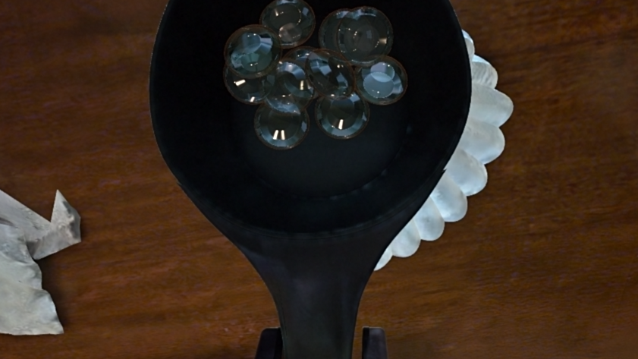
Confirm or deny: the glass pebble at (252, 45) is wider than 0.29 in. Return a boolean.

True

